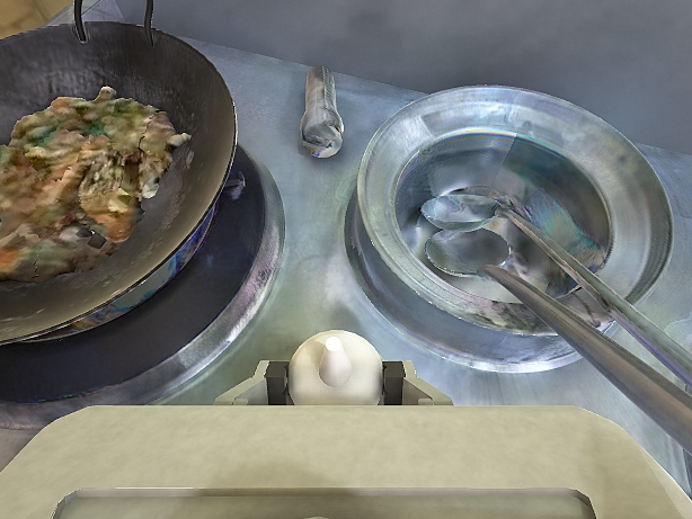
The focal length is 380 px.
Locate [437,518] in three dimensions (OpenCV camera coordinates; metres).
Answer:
(0.024, 0.069, 0.097)

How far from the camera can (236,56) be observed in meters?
0.634

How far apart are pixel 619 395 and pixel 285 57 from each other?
630 millimetres

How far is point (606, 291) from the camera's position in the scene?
1.064ft

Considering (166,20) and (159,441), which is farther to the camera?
(166,20)

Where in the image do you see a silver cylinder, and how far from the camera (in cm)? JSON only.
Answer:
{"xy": [324, 136], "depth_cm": 48.6}

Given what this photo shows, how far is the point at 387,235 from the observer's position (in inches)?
14.92

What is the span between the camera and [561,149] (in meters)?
0.455

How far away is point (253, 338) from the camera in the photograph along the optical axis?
386mm

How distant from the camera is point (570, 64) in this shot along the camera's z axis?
1.606 feet

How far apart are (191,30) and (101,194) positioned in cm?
37.3

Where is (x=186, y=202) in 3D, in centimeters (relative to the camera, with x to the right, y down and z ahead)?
(-16.2, -5.6, 39.4)

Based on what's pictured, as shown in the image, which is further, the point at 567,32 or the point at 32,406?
the point at 567,32

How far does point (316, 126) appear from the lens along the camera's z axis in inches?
18.68

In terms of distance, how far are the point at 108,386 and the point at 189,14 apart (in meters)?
0.572

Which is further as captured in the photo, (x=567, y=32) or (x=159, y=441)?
(x=567, y=32)

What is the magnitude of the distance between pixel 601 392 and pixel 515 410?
29.8 cm

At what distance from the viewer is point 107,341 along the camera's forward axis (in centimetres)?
32.8

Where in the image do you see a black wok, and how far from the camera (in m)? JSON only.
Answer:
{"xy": [153, 74], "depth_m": 0.442}
